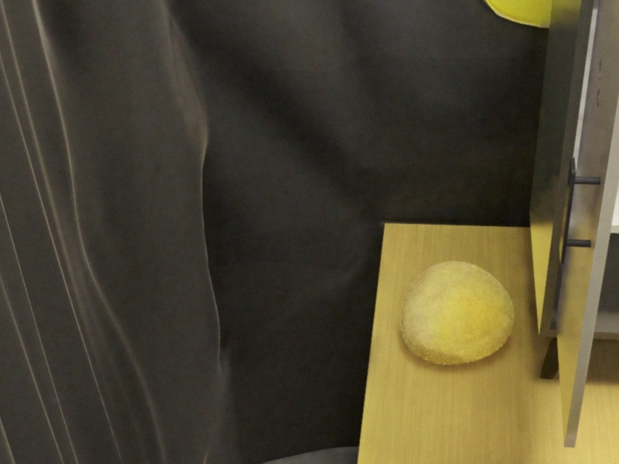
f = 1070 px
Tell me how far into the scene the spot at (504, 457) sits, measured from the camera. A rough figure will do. The spot at (504, 457) lies at roughly 5 ft from the camera.
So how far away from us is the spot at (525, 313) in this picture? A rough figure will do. From the lens, the spot at (525, 313) is about 6 ft away.
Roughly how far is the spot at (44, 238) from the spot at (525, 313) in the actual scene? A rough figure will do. Measured in 3D, the distance from the spot at (44, 238) to the spot at (525, 313) is 3 ft.
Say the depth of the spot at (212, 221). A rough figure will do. Looking through the camera, the spot at (212, 221) is about 7 ft away.
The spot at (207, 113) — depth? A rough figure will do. The spot at (207, 113) has a depth from the camera of 6 ft.
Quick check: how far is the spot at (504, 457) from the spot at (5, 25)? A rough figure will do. Straight-line distance, the spot at (504, 457) to the spot at (5, 25): 3 ft.
